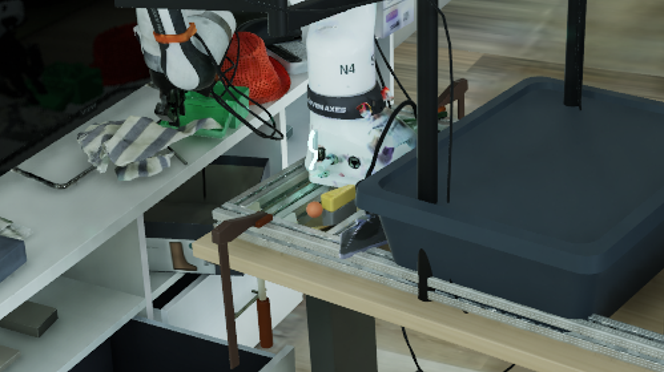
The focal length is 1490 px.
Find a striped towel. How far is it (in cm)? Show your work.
Position in the image: (139, 133)
Edge pixels: (146, 117), (157, 172)
Apparent size = √((157 - 146)² + (172 - 117)²) = 56 px
Physical size ≈ 10.9 cm
Distance from the camera = focal length × physical size / apparent size = 1490 × 10.9 / 56 = 290.0 cm
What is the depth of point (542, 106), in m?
2.39
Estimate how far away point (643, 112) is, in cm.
235.2
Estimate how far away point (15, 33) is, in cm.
275.4
